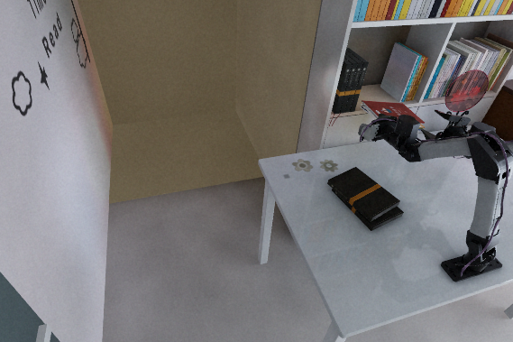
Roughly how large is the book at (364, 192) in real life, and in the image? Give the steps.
True size ≈ 23.1 cm
Edge pixels: (342, 173), (386, 212)
Apparent size = √((386 - 342)² + (212 - 173)²) = 59 px
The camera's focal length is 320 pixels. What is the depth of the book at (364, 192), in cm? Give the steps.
Distance from the camera = focal length · true size / apparent size = 320 · 23.1 / 59 = 125.3 cm
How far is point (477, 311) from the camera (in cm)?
171.1
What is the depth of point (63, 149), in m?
1.397
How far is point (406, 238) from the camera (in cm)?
114.1
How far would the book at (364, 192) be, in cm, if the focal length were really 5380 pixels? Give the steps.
Distance from the camera = focal length · true size / apparent size = 5380 · 23.1 / 59 = 2106.4 cm
